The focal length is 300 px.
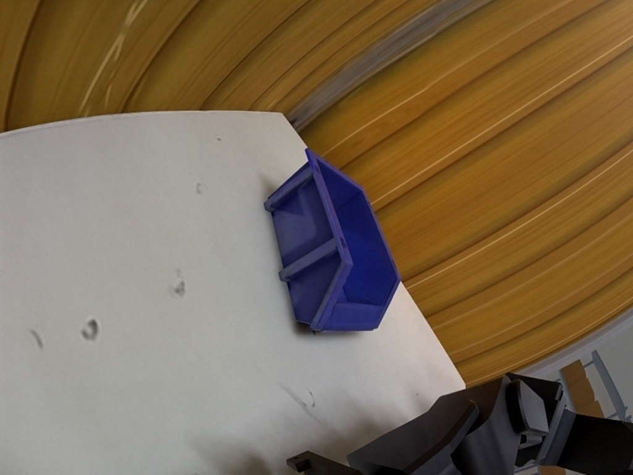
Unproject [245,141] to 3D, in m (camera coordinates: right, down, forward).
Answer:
(-0.093, -0.126, 0.374)

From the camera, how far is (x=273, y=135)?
452 millimetres

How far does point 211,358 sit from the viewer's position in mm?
187

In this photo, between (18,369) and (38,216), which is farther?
(38,216)

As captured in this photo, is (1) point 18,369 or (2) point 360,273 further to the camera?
(2) point 360,273

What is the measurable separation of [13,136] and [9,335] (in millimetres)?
137

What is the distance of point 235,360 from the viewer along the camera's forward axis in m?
0.202

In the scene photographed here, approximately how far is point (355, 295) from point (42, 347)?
1.044 feet

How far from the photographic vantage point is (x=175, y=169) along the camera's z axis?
9.78 inches

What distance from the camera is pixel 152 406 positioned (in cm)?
13.6

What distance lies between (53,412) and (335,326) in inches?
9.21

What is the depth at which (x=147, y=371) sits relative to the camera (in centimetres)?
14.6

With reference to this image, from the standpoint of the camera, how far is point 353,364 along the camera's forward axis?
1.027ft

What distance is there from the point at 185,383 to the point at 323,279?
149 millimetres

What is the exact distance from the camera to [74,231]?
0.481ft

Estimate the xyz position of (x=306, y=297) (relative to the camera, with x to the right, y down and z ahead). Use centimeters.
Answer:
(-1.0, 5.6, 27.6)

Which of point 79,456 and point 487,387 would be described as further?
point 487,387
